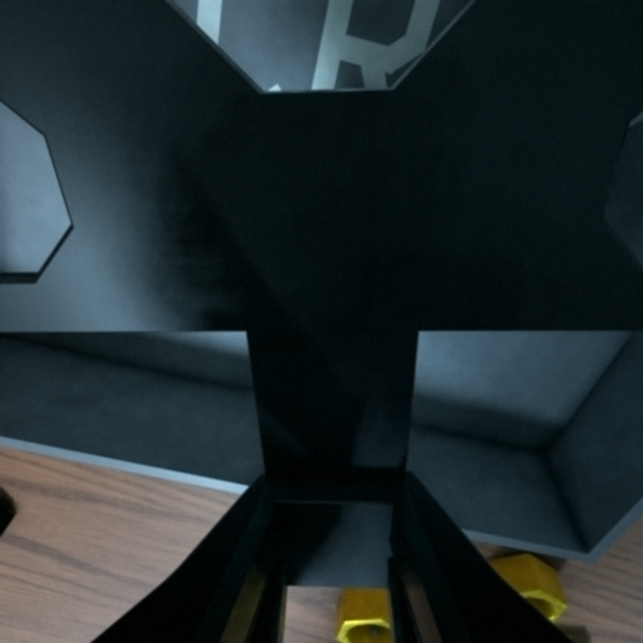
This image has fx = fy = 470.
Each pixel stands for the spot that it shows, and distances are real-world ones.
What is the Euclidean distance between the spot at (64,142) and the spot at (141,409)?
around 0.098 m
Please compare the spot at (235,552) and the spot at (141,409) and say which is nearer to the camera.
the spot at (235,552)
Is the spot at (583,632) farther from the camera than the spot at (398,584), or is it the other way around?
the spot at (583,632)
